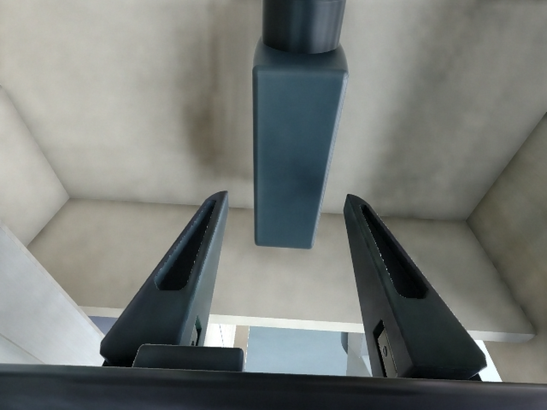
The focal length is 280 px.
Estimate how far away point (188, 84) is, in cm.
16.1
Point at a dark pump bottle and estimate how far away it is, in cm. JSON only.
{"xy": [285, 137], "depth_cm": 11.3}
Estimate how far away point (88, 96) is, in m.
0.17
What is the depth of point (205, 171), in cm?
20.3
